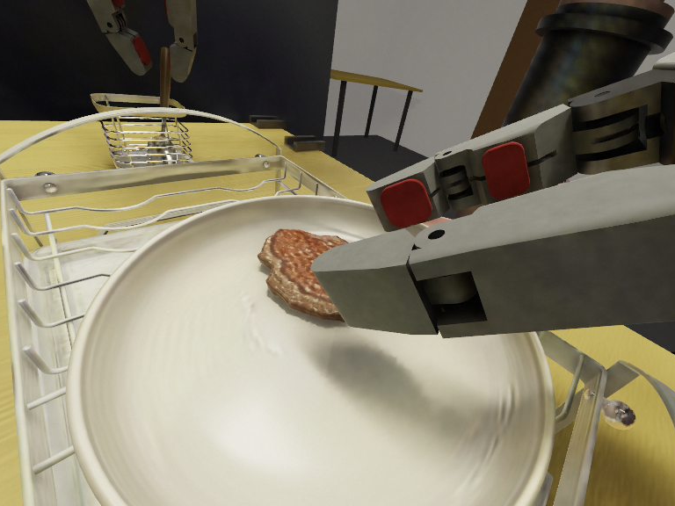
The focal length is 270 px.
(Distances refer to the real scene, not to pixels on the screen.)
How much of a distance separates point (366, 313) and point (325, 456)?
59 millimetres

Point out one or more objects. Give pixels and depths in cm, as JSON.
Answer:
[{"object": "white dish rack", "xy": [24, 366], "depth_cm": 13.5}, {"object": "wire basket", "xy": [137, 157], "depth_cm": 48.0}]

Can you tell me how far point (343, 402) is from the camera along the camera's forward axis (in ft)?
0.416

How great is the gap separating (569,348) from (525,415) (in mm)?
103

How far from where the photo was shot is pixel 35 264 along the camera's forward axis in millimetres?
264

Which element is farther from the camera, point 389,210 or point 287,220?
point 287,220

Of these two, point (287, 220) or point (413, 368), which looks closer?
point (413, 368)

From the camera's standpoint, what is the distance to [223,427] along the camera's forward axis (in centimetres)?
11.5

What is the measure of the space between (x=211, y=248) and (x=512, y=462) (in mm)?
193

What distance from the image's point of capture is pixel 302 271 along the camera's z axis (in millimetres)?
180

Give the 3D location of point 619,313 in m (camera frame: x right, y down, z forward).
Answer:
(0.078, 0.017, 0.067)

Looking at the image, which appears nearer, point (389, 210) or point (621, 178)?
point (621, 178)

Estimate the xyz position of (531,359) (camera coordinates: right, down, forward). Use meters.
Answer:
(0.100, 0.054, 0.129)

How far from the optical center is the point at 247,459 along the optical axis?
107 millimetres

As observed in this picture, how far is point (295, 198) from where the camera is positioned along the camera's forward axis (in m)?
0.219

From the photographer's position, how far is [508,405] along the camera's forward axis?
0.124 metres

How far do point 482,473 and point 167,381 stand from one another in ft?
0.447

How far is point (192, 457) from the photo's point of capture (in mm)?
105
